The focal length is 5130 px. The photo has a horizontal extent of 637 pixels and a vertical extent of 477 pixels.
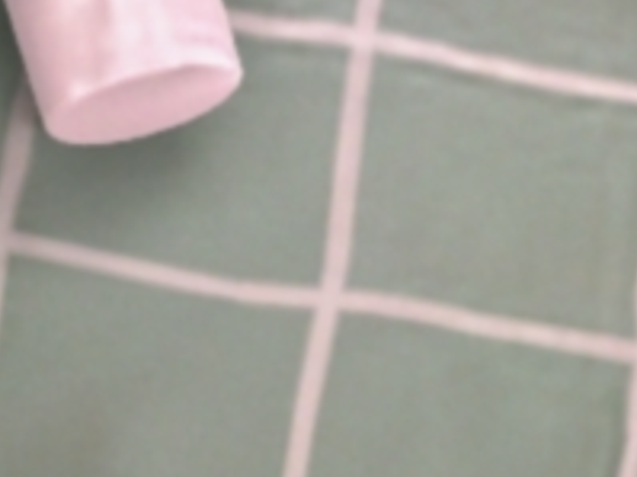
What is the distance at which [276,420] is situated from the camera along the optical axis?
2.465 feet

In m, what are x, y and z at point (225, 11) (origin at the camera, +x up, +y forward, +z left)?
(0.034, 0.762, 0.014)

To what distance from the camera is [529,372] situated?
2.472ft

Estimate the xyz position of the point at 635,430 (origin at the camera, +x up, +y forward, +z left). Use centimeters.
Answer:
(-2.8, 75.2, -4.6)

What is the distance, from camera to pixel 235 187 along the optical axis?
0.757 meters

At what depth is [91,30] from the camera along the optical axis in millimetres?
726

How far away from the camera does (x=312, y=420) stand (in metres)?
0.752

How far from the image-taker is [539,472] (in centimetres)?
75.1

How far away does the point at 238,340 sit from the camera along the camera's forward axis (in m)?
0.753

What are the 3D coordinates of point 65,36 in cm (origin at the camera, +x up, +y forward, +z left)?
(2.9, 72.8, 3.6)

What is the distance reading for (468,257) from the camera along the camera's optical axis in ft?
2.482

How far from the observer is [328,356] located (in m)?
0.753

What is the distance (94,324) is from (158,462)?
0.88 inches

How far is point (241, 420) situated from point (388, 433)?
0.071 ft

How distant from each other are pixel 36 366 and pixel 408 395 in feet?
0.178

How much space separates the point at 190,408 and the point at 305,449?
0.70 inches
